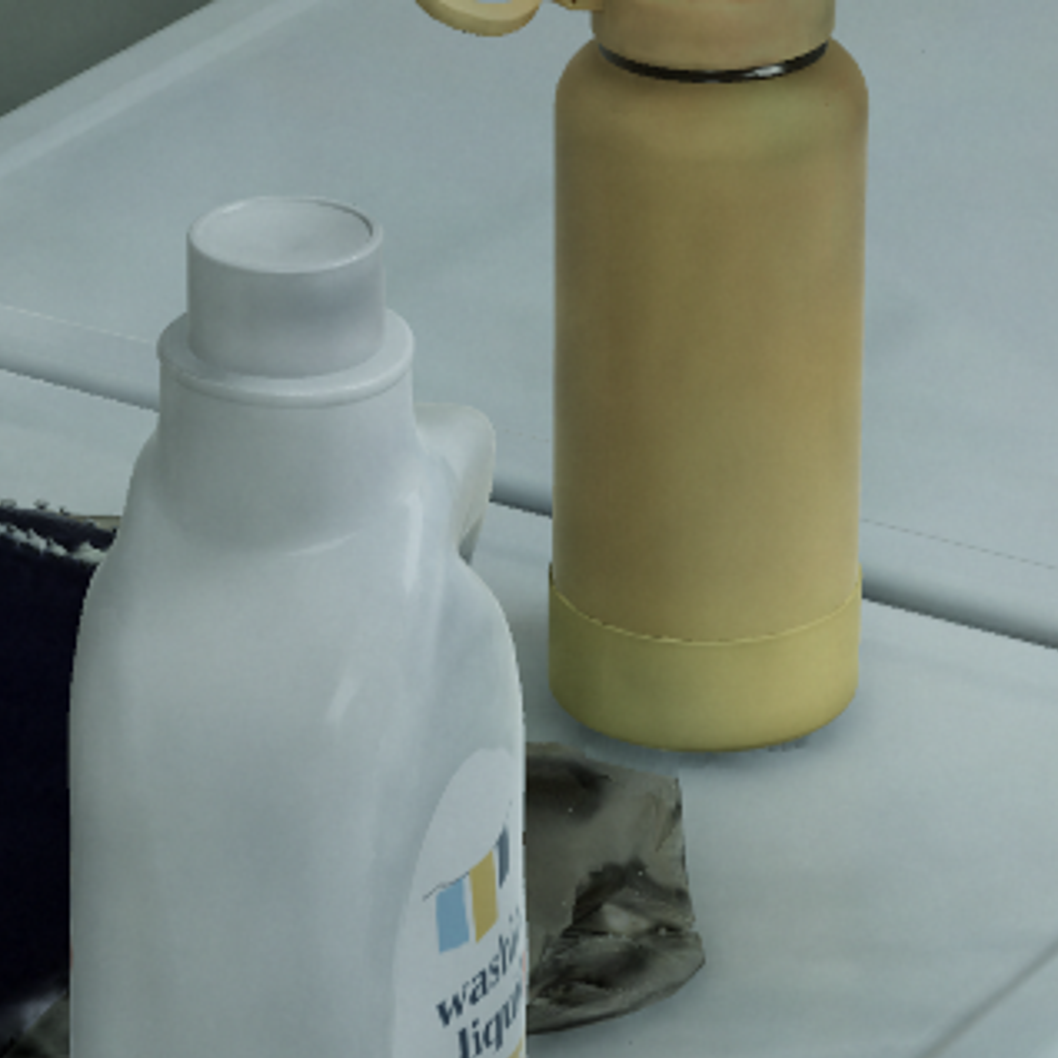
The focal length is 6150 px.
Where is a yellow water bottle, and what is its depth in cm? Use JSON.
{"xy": [770, 201], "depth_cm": 174.2}
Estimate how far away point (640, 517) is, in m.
1.793
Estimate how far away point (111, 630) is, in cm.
142.8
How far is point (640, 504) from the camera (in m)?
1.791
